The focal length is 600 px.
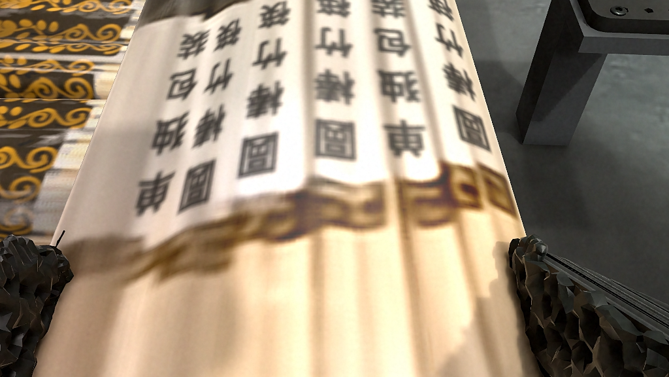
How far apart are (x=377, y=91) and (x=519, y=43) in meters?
0.604

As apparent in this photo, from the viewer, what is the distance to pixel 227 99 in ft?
0.359

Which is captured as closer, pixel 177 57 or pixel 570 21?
pixel 177 57

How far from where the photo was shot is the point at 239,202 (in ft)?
0.302

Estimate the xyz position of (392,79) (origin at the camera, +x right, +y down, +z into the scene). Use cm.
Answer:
(1.1, -2.0, 11.2)

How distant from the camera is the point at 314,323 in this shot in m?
0.077

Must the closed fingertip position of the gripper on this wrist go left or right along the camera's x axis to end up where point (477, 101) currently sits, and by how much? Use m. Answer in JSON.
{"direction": "right", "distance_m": 0.034}

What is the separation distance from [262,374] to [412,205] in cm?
3.4

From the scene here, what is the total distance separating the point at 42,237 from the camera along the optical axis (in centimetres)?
16.4

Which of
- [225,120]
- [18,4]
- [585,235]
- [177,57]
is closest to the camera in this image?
[225,120]

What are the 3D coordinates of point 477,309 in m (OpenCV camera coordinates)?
(0.019, 0.016, 0.080)

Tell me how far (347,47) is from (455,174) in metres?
0.037

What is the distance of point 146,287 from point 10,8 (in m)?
0.191

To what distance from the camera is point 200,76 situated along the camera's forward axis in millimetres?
118

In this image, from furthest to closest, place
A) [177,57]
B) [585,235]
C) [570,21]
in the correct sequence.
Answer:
[585,235]
[570,21]
[177,57]

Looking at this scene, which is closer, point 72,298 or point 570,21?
point 72,298

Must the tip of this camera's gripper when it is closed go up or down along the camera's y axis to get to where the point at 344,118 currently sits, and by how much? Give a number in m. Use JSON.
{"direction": "up", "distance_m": 0.026}

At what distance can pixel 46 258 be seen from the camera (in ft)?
0.277

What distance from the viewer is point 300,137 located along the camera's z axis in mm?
100

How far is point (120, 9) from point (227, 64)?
138mm

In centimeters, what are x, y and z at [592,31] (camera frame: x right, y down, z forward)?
(16.0, -9.7, 37.5)

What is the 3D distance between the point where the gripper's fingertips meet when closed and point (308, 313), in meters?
0.015

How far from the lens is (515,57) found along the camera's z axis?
645 millimetres

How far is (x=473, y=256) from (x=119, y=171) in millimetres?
61

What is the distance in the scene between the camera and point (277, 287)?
0.265 feet

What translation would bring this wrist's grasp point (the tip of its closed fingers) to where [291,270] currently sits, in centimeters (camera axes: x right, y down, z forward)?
(0.1, -0.3, -1.0)
